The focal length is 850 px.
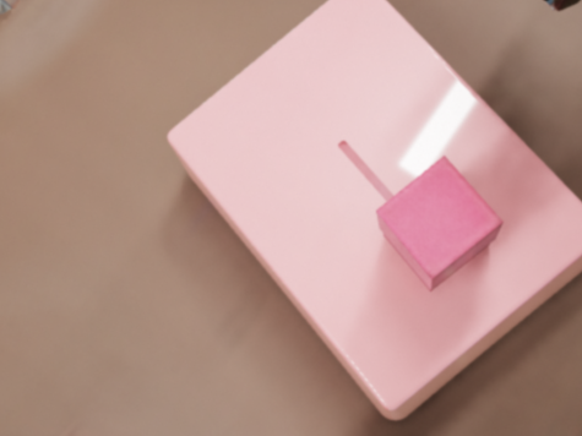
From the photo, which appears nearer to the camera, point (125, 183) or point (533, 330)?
point (533, 330)

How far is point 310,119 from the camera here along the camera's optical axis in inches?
28.52

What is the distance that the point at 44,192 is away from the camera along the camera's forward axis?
862 millimetres

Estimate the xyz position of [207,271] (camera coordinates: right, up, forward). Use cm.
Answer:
(-8.0, -5.1, 81.8)

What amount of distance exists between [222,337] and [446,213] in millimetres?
310

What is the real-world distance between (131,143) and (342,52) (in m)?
0.250

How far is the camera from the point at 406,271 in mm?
685

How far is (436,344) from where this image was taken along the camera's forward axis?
66.9 cm

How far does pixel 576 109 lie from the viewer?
79.8 centimetres

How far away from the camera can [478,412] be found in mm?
753

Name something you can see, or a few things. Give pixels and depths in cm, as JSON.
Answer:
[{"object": "pink box", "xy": [328, 139], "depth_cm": 71.8}, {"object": "pink cube", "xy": [464, 225], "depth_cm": 56.6}]

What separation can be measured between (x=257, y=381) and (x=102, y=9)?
0.423m

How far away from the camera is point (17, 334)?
0.833 meters

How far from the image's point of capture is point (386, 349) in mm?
674

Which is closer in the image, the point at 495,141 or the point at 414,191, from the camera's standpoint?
the point at 414,191

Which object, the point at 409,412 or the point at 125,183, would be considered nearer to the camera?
the point at 409,412

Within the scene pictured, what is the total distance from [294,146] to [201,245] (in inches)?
6.39

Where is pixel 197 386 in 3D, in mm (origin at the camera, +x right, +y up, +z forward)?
(-87, -158, 796)
